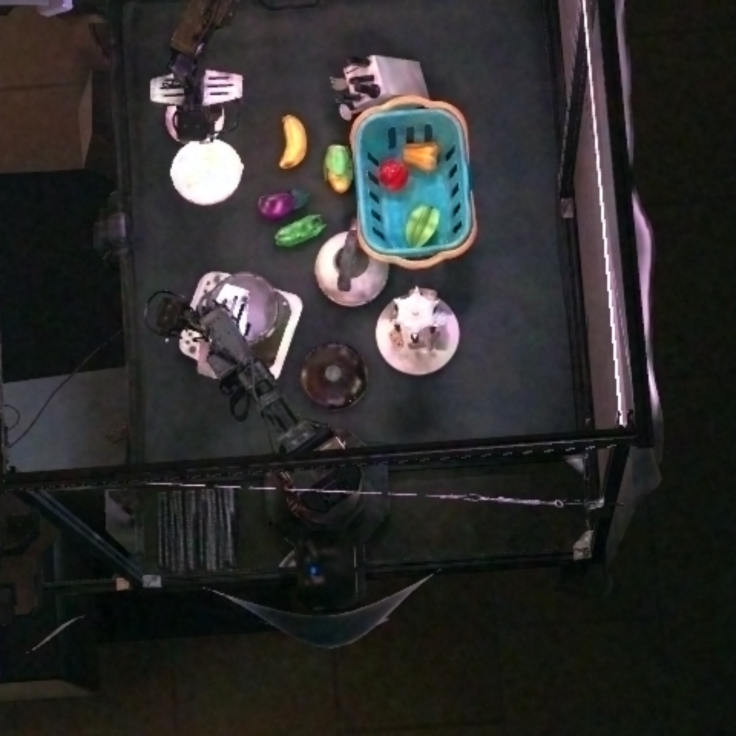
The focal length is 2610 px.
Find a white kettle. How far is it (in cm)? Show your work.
Location: (325, 275)
Edges: (329, 239), (370, 300)
Size in pixels = √((370 - 329)² + (300 - 239)²) = 73 px
Actual size ≈ 12.2 cm
Distance from the camera = focal length × actual size / size in pixels = 2610 × 12.2 / 73 = 436.2 cm
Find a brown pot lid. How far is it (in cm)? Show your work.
Location: (338, 384)
Edges: (299, 376), (367, 376)
Size in pixels = 367 - 299 = 68 px
Actual size ≈ 11.3 cm
Distance from the camera = focal length × actual size / size in pixels = 2610 × 11.3 / 68 = 433.7 cm
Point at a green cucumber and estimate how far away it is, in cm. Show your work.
Location: (285, 238)
Edges: (276, 242), (321, 220)
Size in pixels = √((321 - 276)² + (242 - 220)²) = 50 px
Actual size ≈ 8.5 cm
Distance from the camera = focal length × actual size / size in pixels = 2610 × 8.5 / 50 = 443.7 cm
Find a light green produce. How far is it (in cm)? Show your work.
Location: (428, 221)
Edges: (408, 244), (433, 207)
Size in pixels = √((433 - 408)² + (244 - 207)²) = 45 px
Actual size ≈ 7.6 cm
Distance from the camera = focal length × actual size / size in pixels = 2610 × 7.6 / 45 = 440.8 cm
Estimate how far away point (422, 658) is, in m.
5.007
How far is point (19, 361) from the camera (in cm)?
516.9
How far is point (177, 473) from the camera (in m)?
3.033
